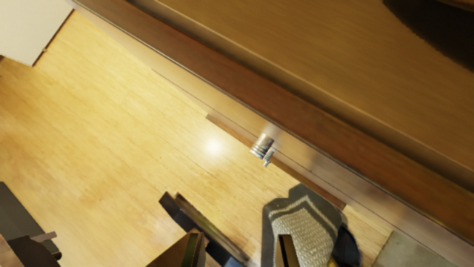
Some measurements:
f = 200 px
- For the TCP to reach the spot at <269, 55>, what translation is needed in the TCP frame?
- The move that takes the tool tip to the spot at <269, 55>, in its own frame, is 1.1 cm right, 9.4 cm up and 0.7 cm forward.
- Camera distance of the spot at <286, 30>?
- The distance between the camera and the spot at <286, 30> comes out to 7.7 cm.
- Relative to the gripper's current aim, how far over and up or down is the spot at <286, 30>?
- The gripper is lined up with the spot at <286, 30> once it moves 1.8 cm right and 10.3 cm up.
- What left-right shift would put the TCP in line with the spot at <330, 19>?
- Compared with the fingertips, the spot at <330, 19> sits off to the side by 3.4 cm right.
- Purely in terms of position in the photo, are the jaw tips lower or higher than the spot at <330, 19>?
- In the photo, the jaw tips appear lower than the spot at <330, 19>.
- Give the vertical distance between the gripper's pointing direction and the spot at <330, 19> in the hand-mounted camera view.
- In the end effector frame, the vertical misalignment between the approach axis and the spot at <330, 19> is 10.7 cm up.
